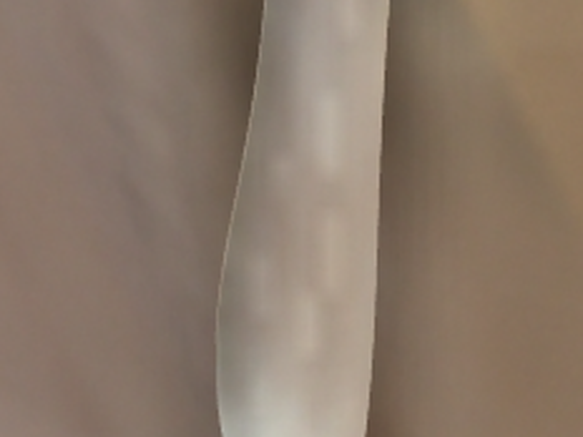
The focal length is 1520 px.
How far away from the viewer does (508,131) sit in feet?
0.472

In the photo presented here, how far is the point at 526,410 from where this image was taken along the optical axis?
0.159 m

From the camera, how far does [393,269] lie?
0.158 metres

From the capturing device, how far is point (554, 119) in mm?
141

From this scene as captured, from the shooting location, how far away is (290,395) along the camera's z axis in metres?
0.138

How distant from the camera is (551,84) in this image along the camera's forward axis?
139mm

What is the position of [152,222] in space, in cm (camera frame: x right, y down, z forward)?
(-1.6, 0.0, 17.2)

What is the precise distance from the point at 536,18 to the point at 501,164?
0.015 meters

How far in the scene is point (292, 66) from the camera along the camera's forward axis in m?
0.127

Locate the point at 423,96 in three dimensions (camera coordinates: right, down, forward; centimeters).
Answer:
(1.3, -1.2, 14.7)

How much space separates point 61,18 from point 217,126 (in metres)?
0.021

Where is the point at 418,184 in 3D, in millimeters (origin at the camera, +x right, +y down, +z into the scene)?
(13, -3, 152)

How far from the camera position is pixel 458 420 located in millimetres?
164

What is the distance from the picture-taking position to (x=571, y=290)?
149 mm
